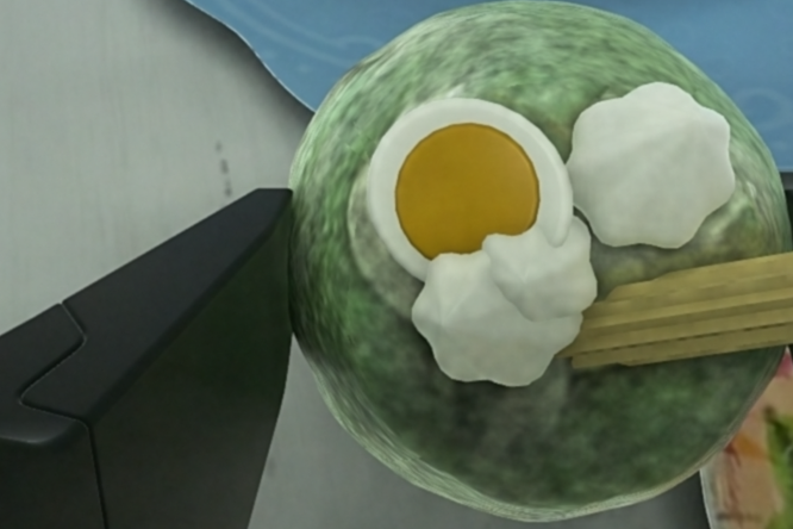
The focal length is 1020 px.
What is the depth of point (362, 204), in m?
0.09
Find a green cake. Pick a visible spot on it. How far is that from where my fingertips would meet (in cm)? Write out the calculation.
Where the fingertips would meet: at (519, 236), depth ≈ 10.9 cm
Green cake: at (553, 311), depth ≈ 7.9 cm
Ahead = object depth - fingertip depth = 7.9 - 10.9 = -3.0 cm
Right of the fingertips ≈ -0.1 cm
Down from the fingertips ≈ 0.2 cm
Distance = sqrt(ahead^2 + right^2 + down^2) = sqrt((-3.0)^2 + (-0.1)^2 + 0.2^2) = 3.0 cm
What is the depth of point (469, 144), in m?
0.08
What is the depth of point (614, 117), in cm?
7.8
